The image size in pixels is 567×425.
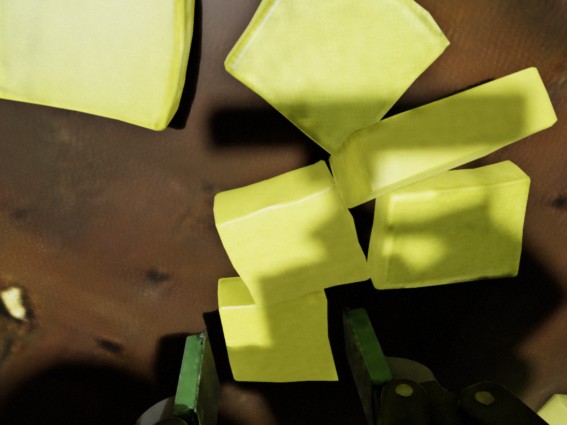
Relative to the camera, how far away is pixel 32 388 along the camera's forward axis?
18.0 centimetres

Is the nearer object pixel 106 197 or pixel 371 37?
pixel 371 37

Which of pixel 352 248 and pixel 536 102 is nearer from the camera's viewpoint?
pixel 536 102

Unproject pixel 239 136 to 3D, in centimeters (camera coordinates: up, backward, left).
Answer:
(2.4, -13.6, 1.4)

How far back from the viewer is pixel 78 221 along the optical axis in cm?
14.5

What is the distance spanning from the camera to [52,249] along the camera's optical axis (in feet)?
0.489

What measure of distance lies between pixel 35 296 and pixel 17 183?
4.7cm

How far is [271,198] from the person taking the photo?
134 mm

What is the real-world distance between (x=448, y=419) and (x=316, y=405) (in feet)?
0.353

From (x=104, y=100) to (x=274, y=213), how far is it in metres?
0.056

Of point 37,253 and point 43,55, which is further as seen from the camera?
point 37,253

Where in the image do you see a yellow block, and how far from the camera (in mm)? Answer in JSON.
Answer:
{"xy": [285, 215], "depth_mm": 132}

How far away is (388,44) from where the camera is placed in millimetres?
111

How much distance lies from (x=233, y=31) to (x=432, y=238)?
3.60 inches

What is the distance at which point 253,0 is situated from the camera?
11.8cm

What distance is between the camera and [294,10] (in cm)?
10.5

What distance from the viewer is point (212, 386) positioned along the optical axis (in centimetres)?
14.5

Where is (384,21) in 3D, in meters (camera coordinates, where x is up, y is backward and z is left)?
(0.048, -0.109, -0.026)
